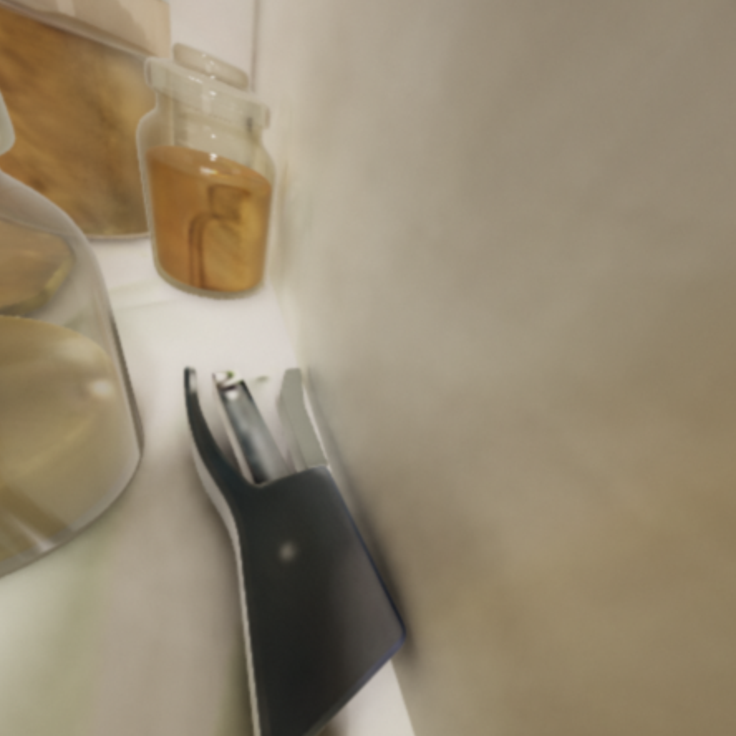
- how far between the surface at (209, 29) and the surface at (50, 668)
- about 43cm
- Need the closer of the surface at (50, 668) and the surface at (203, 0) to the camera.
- the surface at (50, 668)
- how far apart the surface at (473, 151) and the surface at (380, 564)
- about 13cm
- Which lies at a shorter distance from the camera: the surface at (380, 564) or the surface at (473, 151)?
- the surface at (473, 151)
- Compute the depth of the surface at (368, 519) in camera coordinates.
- about 12cm
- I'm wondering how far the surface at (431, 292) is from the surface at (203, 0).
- about 38cm
